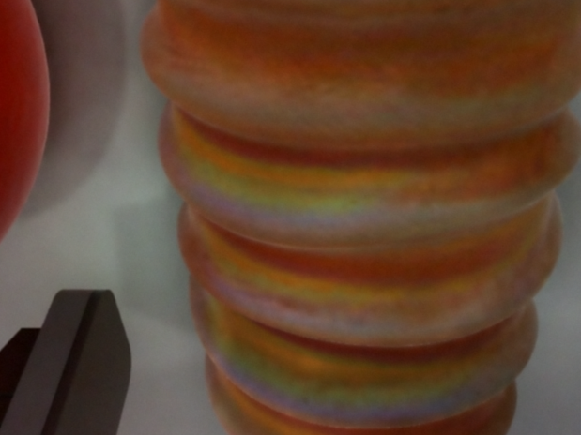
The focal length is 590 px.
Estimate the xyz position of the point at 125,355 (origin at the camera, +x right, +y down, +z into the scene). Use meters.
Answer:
(-0.027, 0.022, 0.097)

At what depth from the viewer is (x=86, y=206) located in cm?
11.9

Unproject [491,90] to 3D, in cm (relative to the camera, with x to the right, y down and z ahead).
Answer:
(2.2, -1.4, 6.5)

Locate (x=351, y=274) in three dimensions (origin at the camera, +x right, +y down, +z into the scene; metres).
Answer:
(0.008, 0.008, 0.080)

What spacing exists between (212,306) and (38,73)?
0.155 ft

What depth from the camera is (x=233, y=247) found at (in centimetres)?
8.7

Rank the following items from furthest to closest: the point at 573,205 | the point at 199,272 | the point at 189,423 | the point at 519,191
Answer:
the point at 189,423 > the point at 573,205 > the point at 199,272 > the point at 519,191

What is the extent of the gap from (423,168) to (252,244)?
2.7 cm

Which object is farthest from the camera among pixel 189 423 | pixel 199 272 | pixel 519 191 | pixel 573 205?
pixel 189 423

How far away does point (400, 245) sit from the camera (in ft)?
0.249

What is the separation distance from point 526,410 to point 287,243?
0.104m

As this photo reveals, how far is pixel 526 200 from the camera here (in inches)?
2.90

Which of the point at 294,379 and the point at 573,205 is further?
the point at 573,205

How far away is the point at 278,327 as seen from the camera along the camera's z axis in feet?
0.284

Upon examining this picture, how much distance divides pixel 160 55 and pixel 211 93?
11mm

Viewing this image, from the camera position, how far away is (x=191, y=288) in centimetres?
11.3

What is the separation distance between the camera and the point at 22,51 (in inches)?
3.13

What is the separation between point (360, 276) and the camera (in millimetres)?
80

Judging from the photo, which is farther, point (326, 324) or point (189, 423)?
point (189, 423)

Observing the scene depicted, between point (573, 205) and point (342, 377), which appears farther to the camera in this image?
point (573, 205)

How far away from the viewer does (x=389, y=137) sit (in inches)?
2.58

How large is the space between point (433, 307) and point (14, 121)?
62 millimetres
